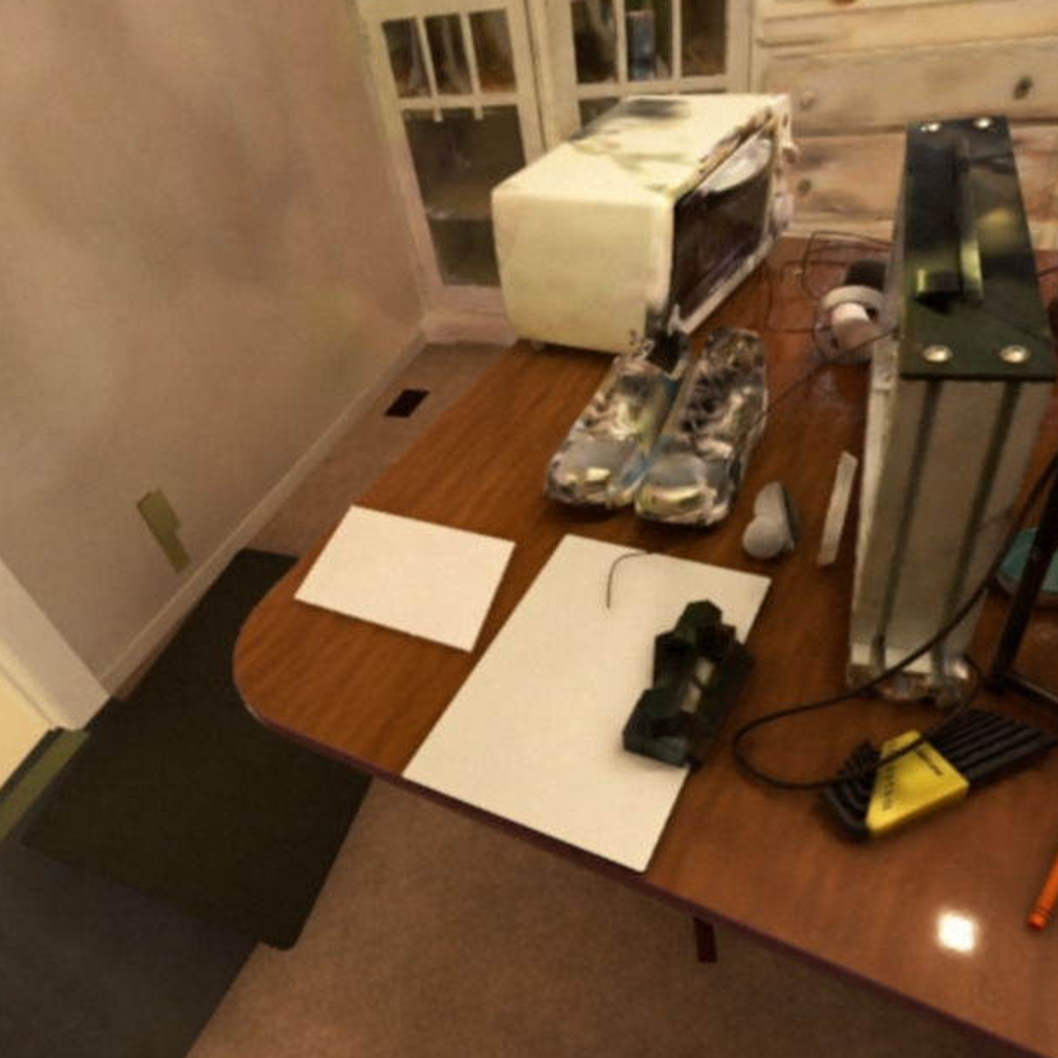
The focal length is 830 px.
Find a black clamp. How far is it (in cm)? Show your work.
Location: (691, 705)
Edge pixels: (652, 667), (732, 710)
Span in pixels = sqrt((732 - 652)^2 + (710 - 667)^2) = 91 px
Physical span: about 7.2 cm
Distance = focal length * physical span / span in pixels = 830 * 7.2 / 91 = 65.7 cm
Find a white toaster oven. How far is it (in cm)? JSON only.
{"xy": [612, 199], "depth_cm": 90.5}
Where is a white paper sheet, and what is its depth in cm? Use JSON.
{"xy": [361, 558], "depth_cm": 85.8}
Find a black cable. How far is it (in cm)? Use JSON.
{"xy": [980, 677], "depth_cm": 56.7}
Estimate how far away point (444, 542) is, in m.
0.853
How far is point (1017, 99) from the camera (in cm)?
179.4
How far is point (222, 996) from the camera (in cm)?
134.6
